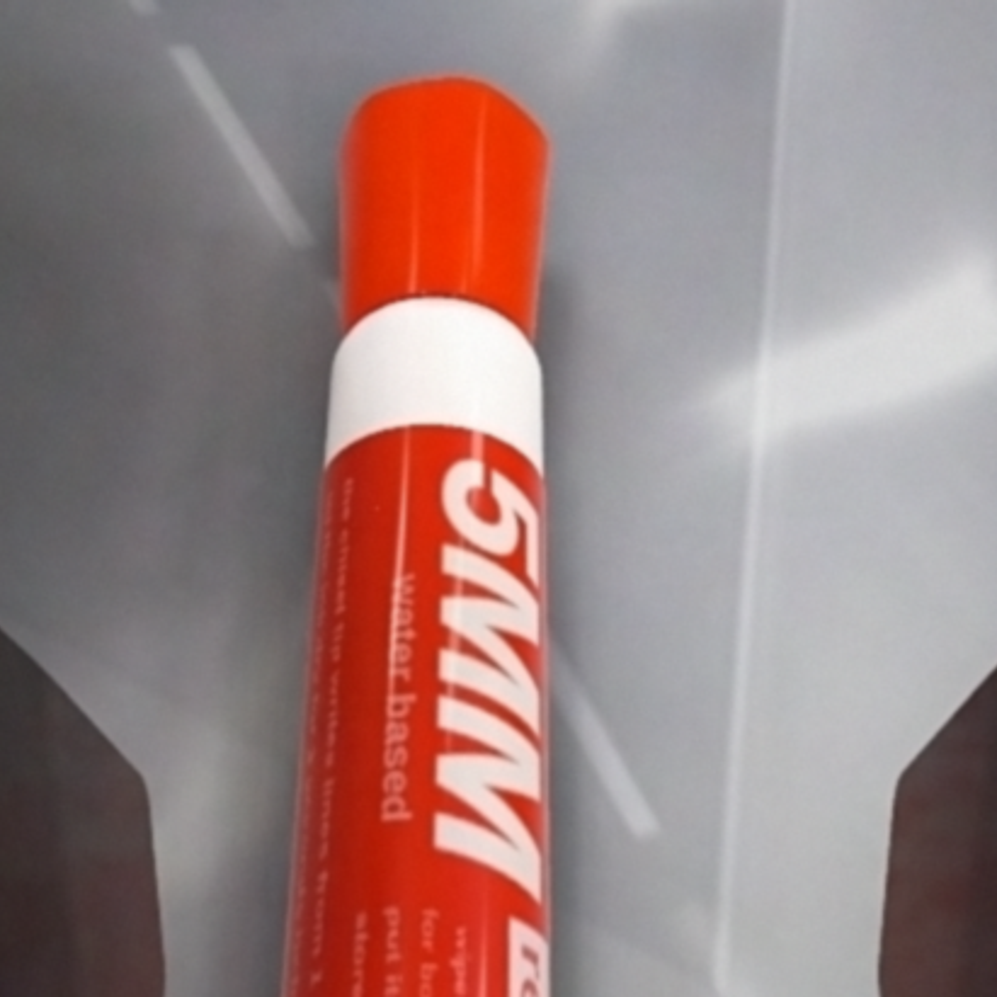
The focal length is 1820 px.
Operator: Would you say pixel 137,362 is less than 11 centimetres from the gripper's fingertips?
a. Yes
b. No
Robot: a
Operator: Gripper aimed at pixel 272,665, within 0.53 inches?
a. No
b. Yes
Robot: a
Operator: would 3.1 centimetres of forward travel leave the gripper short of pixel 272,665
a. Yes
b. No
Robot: a
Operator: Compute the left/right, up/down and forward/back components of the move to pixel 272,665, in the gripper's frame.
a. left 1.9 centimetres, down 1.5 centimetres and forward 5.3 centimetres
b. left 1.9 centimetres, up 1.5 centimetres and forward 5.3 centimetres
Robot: a
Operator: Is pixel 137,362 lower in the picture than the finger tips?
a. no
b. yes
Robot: a
